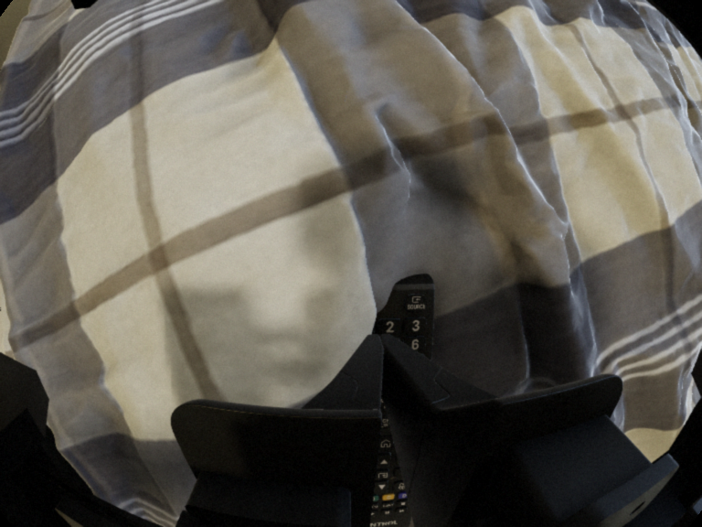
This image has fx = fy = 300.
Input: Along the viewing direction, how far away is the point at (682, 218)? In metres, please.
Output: roughly 0.109 metres
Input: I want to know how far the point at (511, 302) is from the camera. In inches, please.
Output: roughly 5.1 inches
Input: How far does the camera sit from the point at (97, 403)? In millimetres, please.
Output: roughly 115 millimetres
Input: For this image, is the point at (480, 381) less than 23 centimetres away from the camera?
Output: yes
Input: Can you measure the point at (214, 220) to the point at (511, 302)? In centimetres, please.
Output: roughly 13.6 centimetres
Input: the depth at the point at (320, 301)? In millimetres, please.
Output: roughly 108 millimetres
